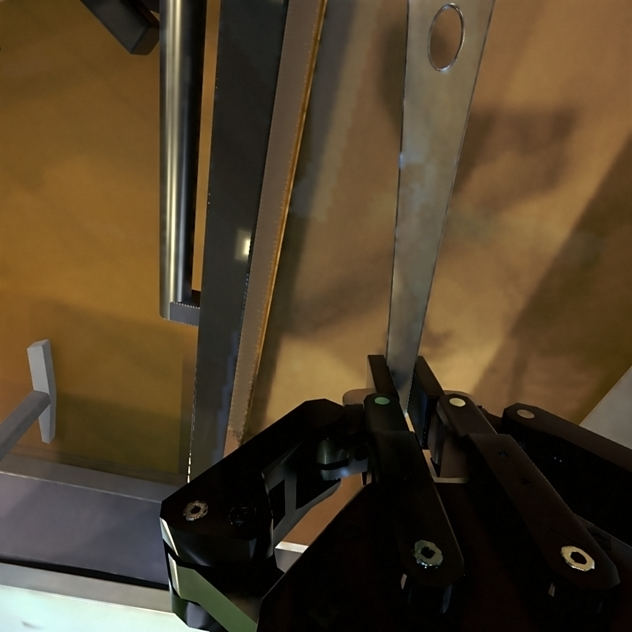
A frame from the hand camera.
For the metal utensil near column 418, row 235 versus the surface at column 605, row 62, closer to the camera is the metal utensil near column 418, row 235.
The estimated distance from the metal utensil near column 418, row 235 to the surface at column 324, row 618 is 11 centimetres.
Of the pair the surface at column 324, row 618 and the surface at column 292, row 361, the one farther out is the surface at column 292, row 361.
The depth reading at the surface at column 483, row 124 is 23 centimetres.
